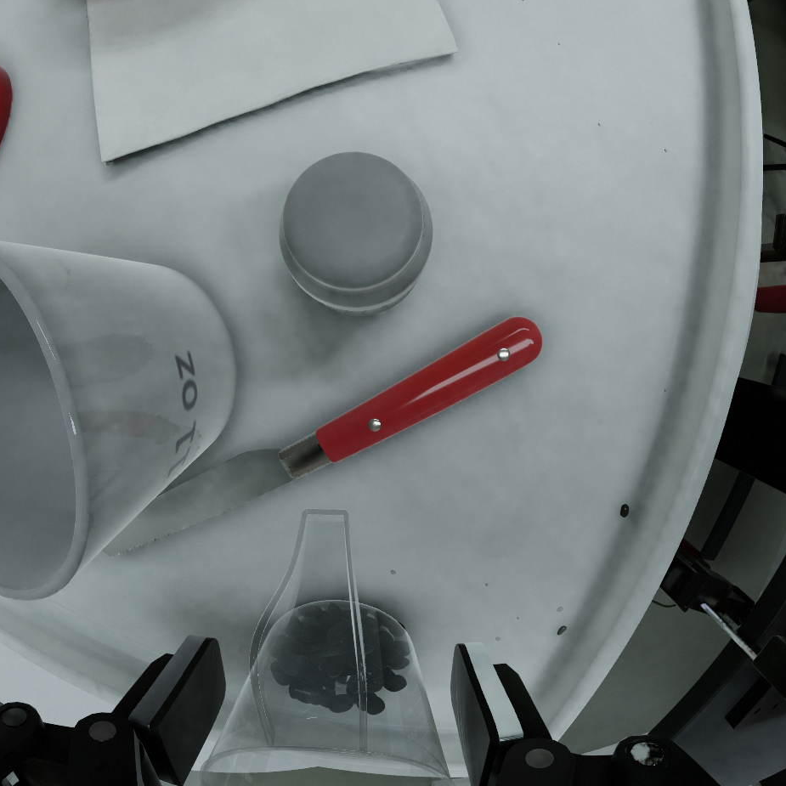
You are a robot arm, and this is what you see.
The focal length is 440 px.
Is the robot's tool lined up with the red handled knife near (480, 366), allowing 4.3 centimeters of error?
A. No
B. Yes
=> A
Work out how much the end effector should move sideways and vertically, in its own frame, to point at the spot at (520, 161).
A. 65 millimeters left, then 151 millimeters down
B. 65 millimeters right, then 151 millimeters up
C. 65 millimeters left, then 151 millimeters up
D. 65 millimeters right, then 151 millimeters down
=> B
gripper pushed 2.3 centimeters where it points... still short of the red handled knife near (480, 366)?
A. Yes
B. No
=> A
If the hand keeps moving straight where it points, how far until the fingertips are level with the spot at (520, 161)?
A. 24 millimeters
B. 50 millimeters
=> B
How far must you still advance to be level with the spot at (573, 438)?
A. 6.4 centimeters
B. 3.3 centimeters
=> A
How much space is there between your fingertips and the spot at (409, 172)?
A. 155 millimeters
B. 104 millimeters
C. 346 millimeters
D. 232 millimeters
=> A
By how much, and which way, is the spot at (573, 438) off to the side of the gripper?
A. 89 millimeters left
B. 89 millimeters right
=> B
